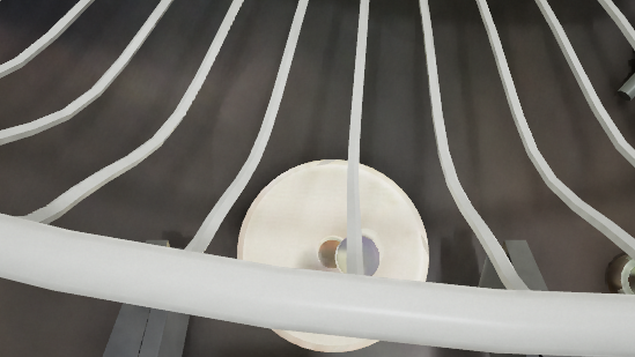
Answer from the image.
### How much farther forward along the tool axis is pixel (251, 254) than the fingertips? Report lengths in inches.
0.2 in.

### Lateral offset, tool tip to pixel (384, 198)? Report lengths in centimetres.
Right 1.1 cm.

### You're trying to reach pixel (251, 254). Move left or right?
Left.

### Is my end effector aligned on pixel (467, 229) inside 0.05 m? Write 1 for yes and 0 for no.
1

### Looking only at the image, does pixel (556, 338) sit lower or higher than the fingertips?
Lower.

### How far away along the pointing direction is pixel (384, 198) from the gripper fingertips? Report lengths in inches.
0.6 in.

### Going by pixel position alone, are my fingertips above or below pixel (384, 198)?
Below.

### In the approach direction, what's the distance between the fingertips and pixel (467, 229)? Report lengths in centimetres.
1.8 cm.

